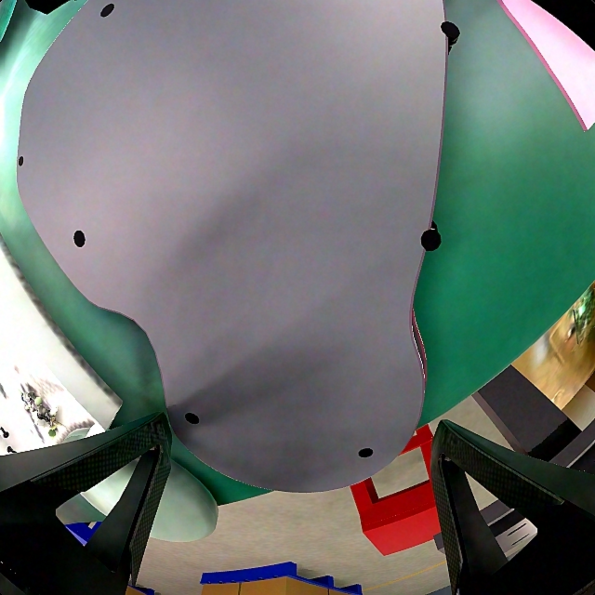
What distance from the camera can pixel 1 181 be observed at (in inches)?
2.68

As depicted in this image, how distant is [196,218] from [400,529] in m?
0.969

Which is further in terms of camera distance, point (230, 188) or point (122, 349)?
point (122, 349)

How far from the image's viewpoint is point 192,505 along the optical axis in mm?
100

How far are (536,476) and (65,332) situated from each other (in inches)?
6.04

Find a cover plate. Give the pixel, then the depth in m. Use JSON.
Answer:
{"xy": [152, 191], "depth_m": 0.062}

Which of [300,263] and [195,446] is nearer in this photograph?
[300,263]

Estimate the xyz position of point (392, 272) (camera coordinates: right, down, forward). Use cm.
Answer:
(2.2, -0.6, 6.5)

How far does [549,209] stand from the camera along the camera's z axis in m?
0.072

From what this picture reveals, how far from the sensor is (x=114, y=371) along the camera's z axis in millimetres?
92

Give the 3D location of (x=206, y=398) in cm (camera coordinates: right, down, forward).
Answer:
(-2.8, 3.1, 8.3)

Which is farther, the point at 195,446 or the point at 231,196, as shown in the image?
the point at 195,446

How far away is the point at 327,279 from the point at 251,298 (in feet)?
0.063

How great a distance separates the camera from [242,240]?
0.065 meters

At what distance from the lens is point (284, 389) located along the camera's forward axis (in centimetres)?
7.9

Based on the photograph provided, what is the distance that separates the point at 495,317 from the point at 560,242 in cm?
4.2

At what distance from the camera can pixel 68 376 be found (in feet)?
0.255

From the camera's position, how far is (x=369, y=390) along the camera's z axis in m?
0.078
